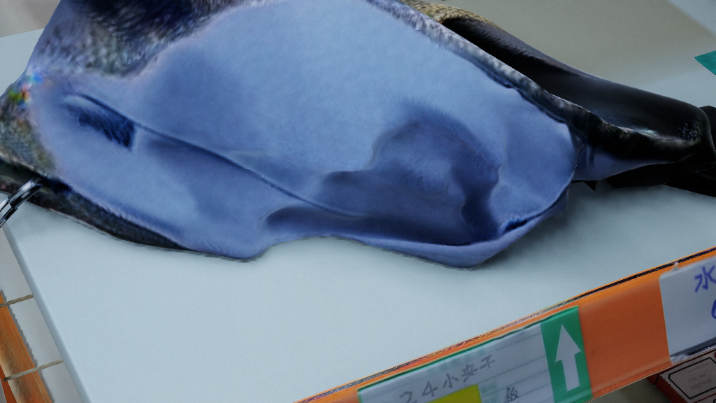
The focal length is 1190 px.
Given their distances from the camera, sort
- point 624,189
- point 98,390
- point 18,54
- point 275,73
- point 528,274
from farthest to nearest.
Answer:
point 18,54, point 624,189, point 528,274, point 275,73, point 98,390

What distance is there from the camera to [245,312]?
0.452 metres

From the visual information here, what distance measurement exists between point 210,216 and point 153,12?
0.269ft

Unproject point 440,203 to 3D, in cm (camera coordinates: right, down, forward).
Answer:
(3.2, 0.1, 46.1)

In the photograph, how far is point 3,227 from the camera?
1.634ft

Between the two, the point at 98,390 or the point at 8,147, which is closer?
the point at 98,390

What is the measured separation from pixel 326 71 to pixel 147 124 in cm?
7.4

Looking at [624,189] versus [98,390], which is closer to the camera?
[98,390]

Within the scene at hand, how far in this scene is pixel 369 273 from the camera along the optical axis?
0.472 metres

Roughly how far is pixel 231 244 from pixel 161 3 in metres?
0.097

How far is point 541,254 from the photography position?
48.6 cm

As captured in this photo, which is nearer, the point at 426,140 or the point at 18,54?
the point at 426,140

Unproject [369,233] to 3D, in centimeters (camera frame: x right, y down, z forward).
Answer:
(0.5, 1.3, 47.9)

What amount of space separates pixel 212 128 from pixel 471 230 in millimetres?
109

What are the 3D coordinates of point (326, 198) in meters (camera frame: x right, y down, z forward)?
(-0.012, -0.001, 0.465)

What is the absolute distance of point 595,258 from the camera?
19.12 inches

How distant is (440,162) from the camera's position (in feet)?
1.481

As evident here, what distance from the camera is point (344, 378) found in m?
0.428

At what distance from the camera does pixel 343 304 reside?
45.7 cm

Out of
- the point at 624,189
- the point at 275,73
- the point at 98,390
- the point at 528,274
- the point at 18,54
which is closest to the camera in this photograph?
the point at 98,390

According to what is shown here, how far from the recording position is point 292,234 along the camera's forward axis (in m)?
0.483

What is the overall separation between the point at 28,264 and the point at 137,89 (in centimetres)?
8.2

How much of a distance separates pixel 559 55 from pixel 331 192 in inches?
7.57
